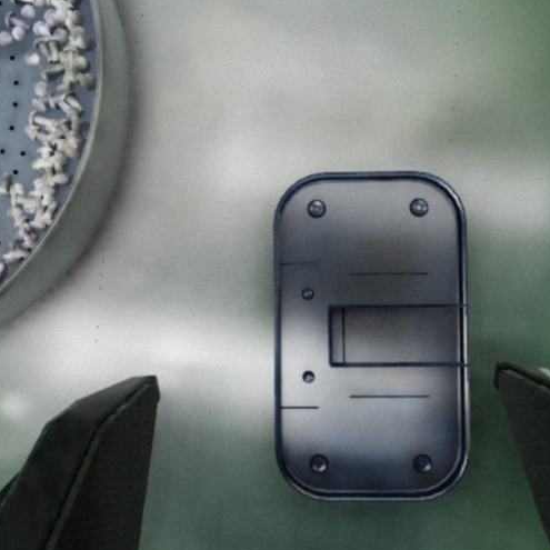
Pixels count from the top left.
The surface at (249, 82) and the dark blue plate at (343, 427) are 79 millimetres apart.
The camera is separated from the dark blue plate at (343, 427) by 118 millimetres.
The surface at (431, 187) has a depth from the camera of 121 millimetres.
